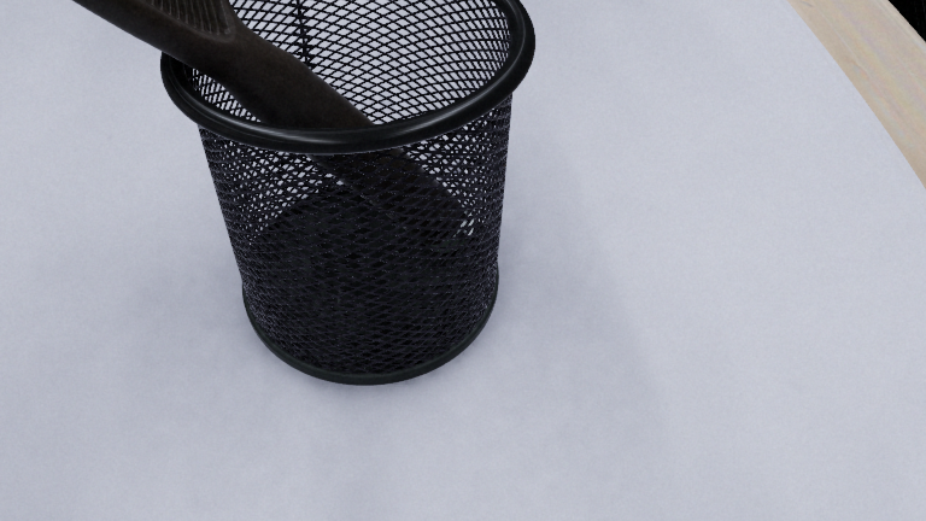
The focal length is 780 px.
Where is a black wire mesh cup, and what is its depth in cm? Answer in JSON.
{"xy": [349, 305], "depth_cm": 24.8}
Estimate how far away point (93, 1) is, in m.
0.13
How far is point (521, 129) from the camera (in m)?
0.30
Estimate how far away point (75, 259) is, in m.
0.27
